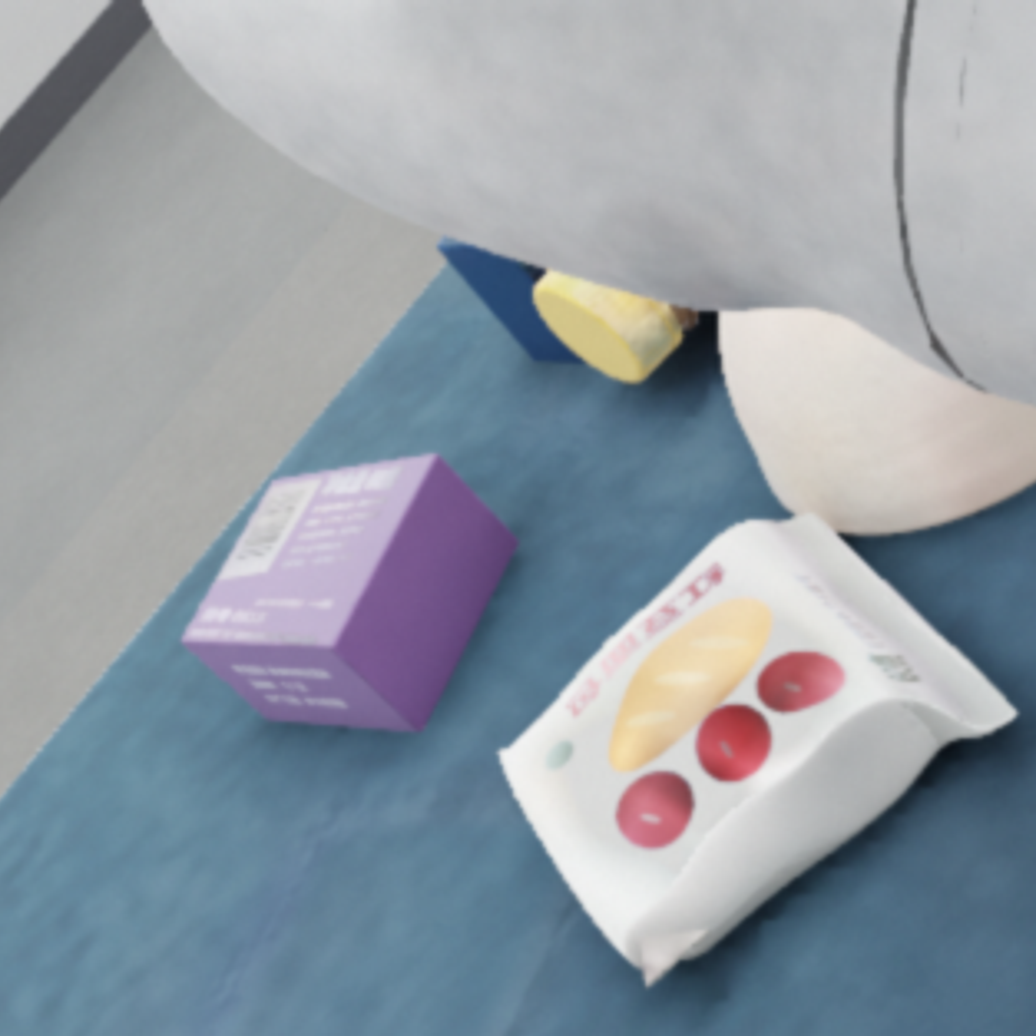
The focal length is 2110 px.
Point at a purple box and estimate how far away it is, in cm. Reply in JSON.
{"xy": [425, 557], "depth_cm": 56.6}
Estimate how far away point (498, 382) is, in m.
0.657
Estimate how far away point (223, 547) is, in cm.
70.4
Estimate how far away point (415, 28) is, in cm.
23.9
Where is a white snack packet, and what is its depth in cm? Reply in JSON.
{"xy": [670, 792], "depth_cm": 44.2}
